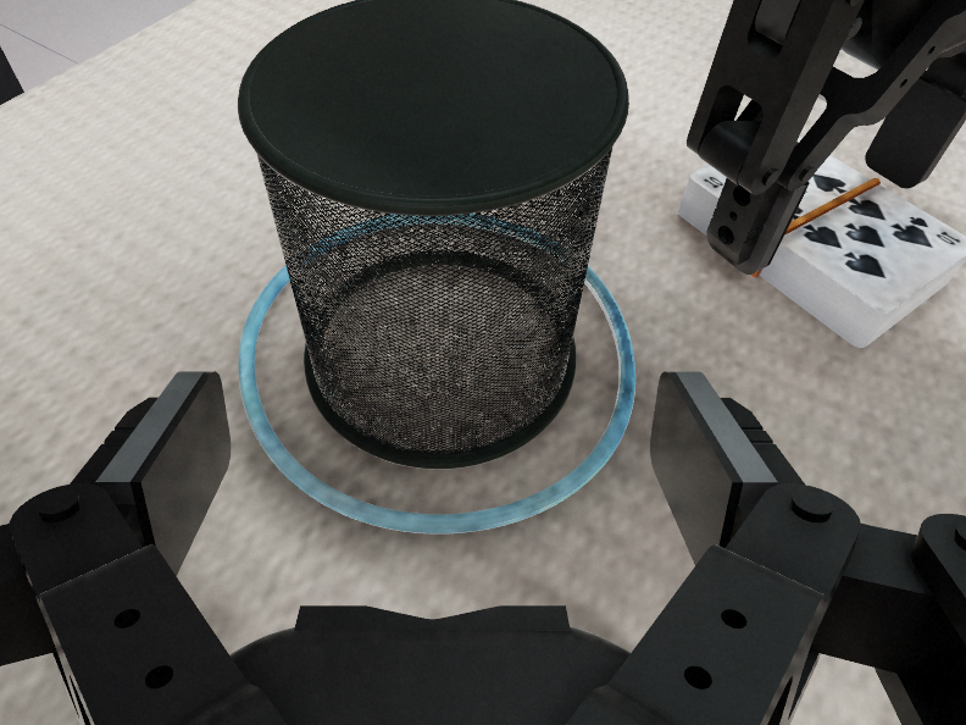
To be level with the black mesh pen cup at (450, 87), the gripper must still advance 3.4 cm.
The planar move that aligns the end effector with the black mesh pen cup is 0.2 cm right and 5.7 cm up.
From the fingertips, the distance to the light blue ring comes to 11.0 cm.
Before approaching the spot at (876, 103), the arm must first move 11.1 cm right and 5.1 cm up.
